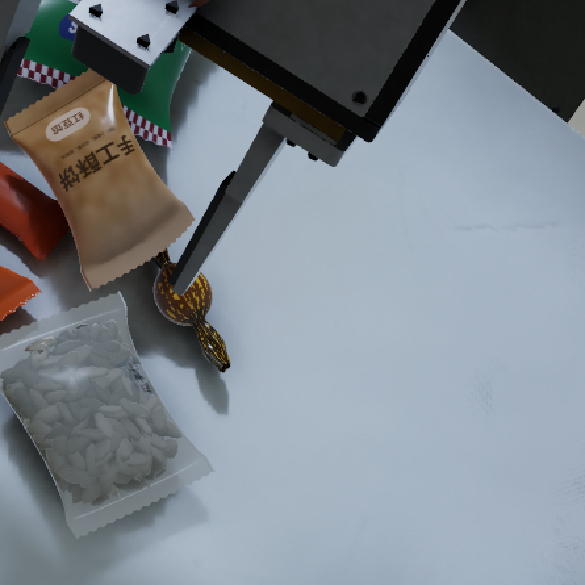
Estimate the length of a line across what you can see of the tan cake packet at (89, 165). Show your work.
True size ≈ 8.4 cm
Endpoints: (48, 96), (146, 261)
Size in pixels = √((146 − 48)² + (261 − 96)²) = 192 px
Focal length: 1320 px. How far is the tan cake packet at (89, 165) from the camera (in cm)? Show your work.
Distance from the camera = focal length × true size ÷ size in pixels = 1320 × 8.4 ÷ 192 = 57.8 cm
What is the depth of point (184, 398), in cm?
56.3
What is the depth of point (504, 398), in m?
0.588
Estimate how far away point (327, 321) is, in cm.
58.6
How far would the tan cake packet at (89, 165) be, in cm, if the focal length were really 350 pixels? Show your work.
Distance from the camera = focal length × true size ÷ size in pixels = 350 × 8.4 ÷ 192 = 15.3 cm
